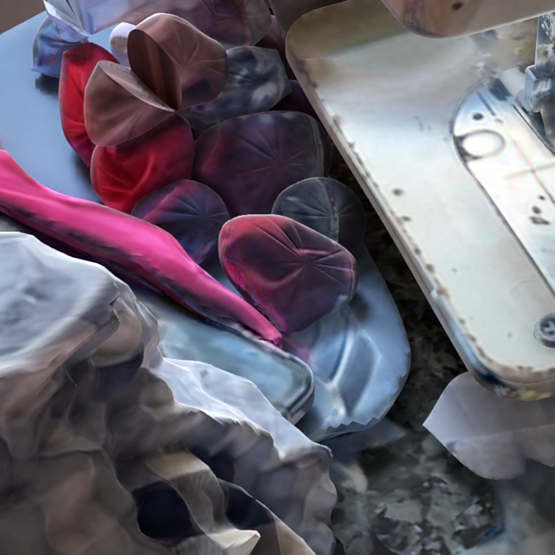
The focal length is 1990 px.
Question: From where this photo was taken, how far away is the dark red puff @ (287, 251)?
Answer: 0.611 meters

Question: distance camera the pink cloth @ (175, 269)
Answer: 0.614 meters

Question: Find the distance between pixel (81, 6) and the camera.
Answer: 0.674 meters

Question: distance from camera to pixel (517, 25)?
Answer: 0.655 meters

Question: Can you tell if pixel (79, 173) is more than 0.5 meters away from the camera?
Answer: Yes

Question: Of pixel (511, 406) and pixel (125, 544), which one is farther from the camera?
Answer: Pixel (511, 406)

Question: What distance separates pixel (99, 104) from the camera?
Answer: 0.637 meters

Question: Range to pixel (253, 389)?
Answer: 0.572 meters

